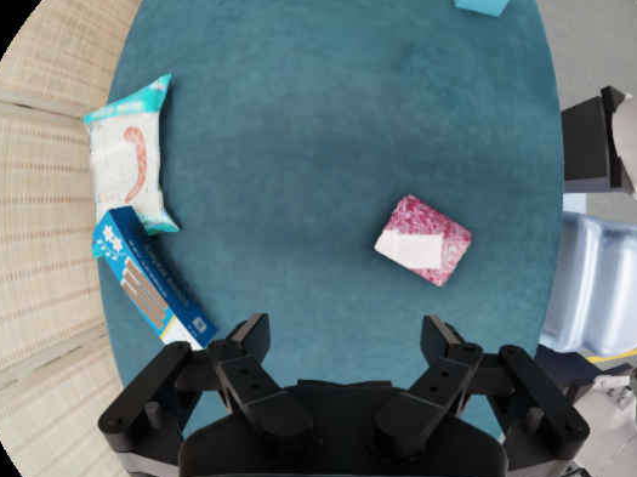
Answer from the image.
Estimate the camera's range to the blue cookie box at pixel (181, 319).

28.1 cm.

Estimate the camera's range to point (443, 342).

10.0 cm.

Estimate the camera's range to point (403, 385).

30.2 cm.

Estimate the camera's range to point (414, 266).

26.9 cm.

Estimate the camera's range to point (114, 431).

4.4 cm.

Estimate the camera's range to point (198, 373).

9.2 cm.

